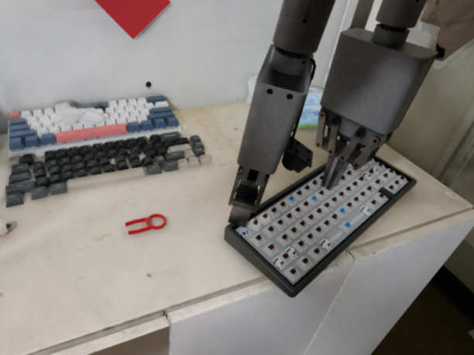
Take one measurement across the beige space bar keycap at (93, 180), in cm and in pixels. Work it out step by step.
Physical size ≈ 11.6 cm
Endpoints: (66, 185), (143, 171)
Apparent size = sqrt((143 - 66)^2 + (185 - 171)^2) = 78 px
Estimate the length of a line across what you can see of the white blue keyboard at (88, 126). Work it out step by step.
Physical size ≈ 28.4 cm
Endpoints: (7, 136), (175, 117)
Apparent size = sqrt((175 - 7)^2 + (136 - 117)^2) = 169 px
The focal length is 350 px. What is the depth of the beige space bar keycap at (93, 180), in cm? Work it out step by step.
Depth = focal length * physical size / apparent size = 350 * 11.6 / 78 = 52.1 cm
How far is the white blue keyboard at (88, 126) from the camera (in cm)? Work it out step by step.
Depth = focal length * physical size / apparent size = 350 * 28.4 / 169 = 58.8 cm
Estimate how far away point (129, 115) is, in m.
0.647
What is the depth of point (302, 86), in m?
0.299
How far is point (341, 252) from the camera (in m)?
0.441
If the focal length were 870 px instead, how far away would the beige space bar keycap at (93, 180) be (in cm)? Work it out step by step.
Depth = focal length * physical size / apparent size = 870 * 11.6 / 78 = 129.4 cm
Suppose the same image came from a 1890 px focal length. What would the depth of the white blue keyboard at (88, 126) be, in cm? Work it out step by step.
Depth = focal length * physical size / apparent size = 1890 * 28.4 / 169 = 317.6 cm
